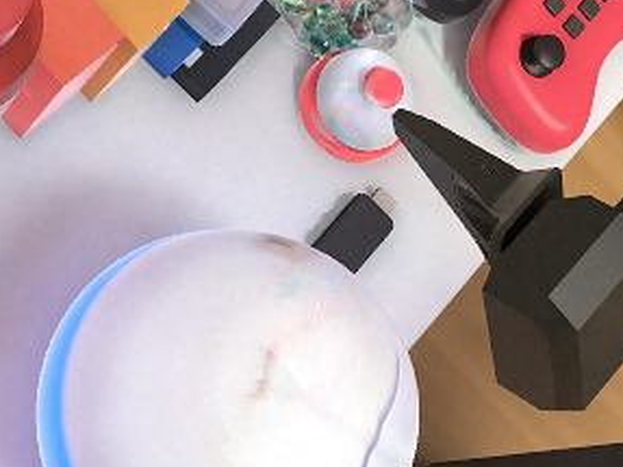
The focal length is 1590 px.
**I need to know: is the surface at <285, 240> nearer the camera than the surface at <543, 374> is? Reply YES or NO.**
NO

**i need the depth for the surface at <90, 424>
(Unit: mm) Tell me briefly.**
The surface at <90, 424> sits about 679 mm away.

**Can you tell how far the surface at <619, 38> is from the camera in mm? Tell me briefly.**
Close to 925 mm.

